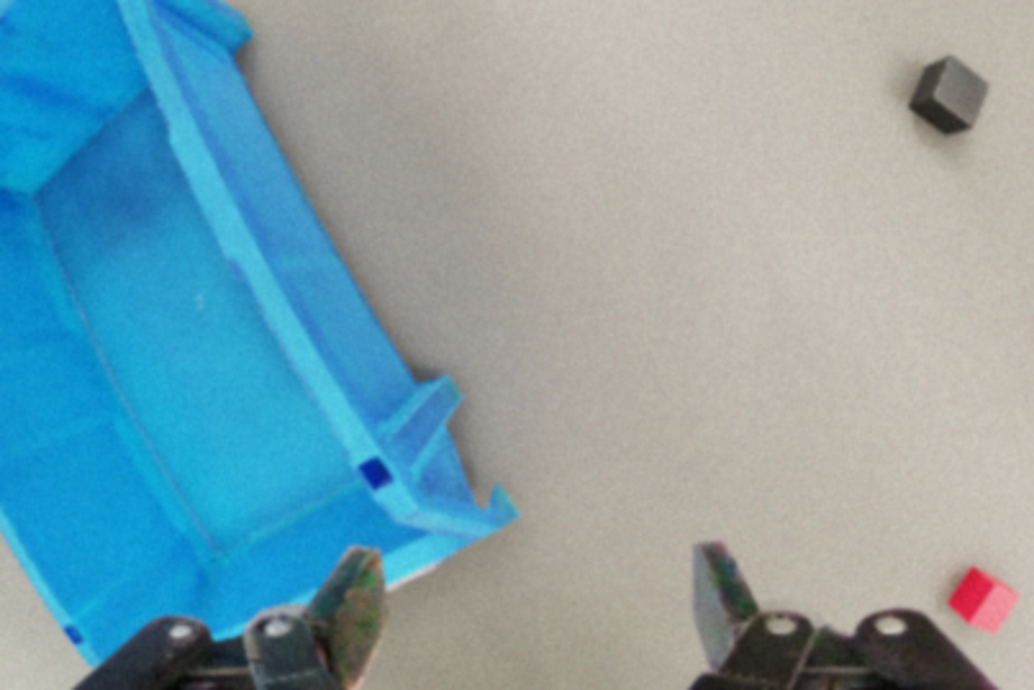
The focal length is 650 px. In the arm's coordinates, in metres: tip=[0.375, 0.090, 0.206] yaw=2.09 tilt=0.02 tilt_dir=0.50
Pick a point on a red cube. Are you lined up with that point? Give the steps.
Red cube: pixel (968, 598)
Spot straight below the gripper: (559, 379)
Gap right in the image ≈ 0.294 m
Gap up in the image ≈ -0.192 m
Image right, in the arm's axes = (cos(yaw), sin(yaw)) = (cos(2.09), sin(2.09)) = (-0.496, 0.868)
Image up, in the arm's axes = (-sin(yaw), cos(yaw)) = (-0.868, -0.496)
Move = gap right · image right + gap up · image up = 0.294 · (-0.496, 0.868) + (-0.192) · (-0.868, -0.496) = (0.021, 0.350) m
Target = tip + move = (0.375, 0.090) + (0.021, 0.350) = (0.396, 0.440) m
Length of the move = √(0.021² + 0.350²) = 0.351 m
Lined up (within 0.02 m)? 0.351 ≥ 0.02, so no
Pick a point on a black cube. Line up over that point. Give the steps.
Black cube: pixel (935, 101)
Spot straight below the gripper: (559, 379)
Gap right in the image ≈ 0.241 m
Gap up in the image ≈ 0.161 m
Image right, in the arm's axes = (cos(yaw), sin(yaw)) = (cos(2.09), sin(2.09)) = (-0.496, 0.868)
Image up, in the arm's axes = (-sin(yaw), cos(yaw)) = (-0.868, -0.496)
Move = gap right · image right + gap up · image up = 0.241 · (-0.496, 0.868) + 0.161 · (-0.868, -0.496) = (-0.259, 0.129) m
Target = tip + move = (0.375, 0.090) + (-0.259, 0.129) = (0.116, 0.219) m
Length of the move = √((-0.259)² + 0.129²) = 0.289 m
Lined up before the move (within 0.02 m)? 0.289 ≥ 0.02, so no
